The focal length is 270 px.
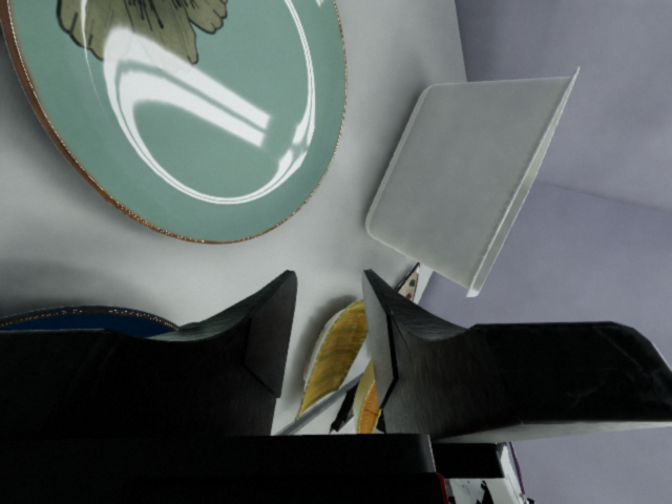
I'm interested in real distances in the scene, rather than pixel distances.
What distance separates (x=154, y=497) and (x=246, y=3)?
22.2 cm

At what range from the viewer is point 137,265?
177 millimetres

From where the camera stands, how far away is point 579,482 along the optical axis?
76.6cm

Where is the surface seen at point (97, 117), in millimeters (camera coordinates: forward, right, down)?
(126, -113, -64)

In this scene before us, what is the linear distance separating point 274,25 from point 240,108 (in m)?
0.058

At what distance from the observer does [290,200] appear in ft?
0.784

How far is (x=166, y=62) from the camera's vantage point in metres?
0.142

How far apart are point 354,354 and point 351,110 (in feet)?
1.385

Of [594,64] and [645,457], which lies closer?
[594,64]

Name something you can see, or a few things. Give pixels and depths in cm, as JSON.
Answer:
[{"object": "yellow container", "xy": [326, 358], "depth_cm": 46.7}, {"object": "white plastic bin", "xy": [474, 189], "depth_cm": 31.0}]

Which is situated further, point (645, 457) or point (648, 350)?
point (645, 457)

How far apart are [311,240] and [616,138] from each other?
616 millimetres

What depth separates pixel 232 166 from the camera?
194 mm

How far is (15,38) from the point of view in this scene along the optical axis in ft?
0.307

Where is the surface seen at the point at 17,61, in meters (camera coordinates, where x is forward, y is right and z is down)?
(0.096, -0.114, -0.068)

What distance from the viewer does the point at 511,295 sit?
863mm

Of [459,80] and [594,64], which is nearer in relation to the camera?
[594,64]

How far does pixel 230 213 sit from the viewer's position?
202mm
